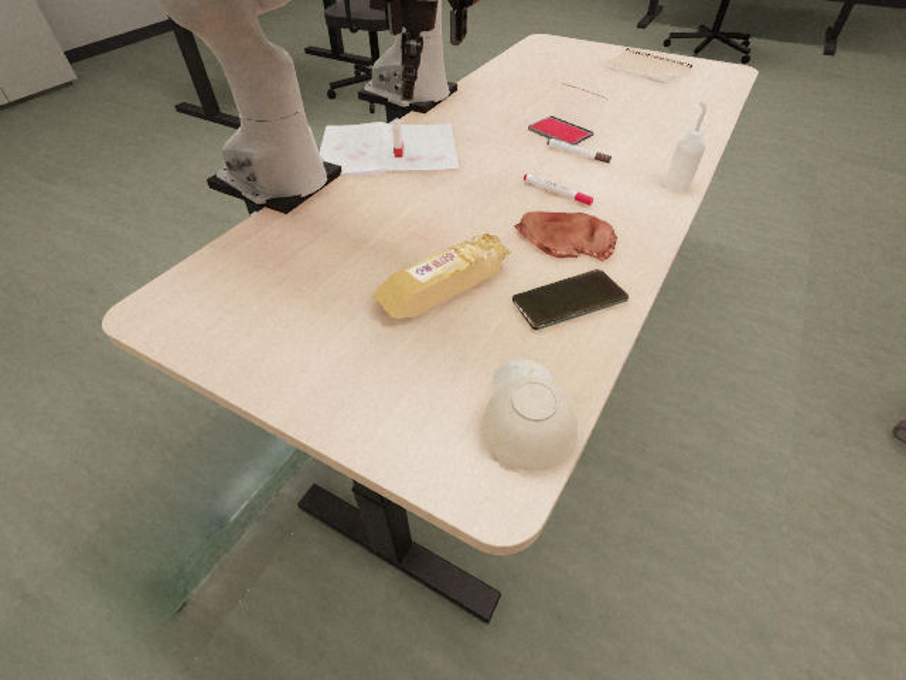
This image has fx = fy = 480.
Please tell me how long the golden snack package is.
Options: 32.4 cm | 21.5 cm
21.5 cm
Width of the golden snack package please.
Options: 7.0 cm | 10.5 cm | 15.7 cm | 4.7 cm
7.0 cm
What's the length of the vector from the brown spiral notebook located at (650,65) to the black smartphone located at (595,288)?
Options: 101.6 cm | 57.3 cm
101.6 cm
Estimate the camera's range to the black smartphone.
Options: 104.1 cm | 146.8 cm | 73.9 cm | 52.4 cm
73.9 cm
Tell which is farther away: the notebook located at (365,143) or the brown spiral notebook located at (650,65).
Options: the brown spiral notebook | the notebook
the brown spiral notebook
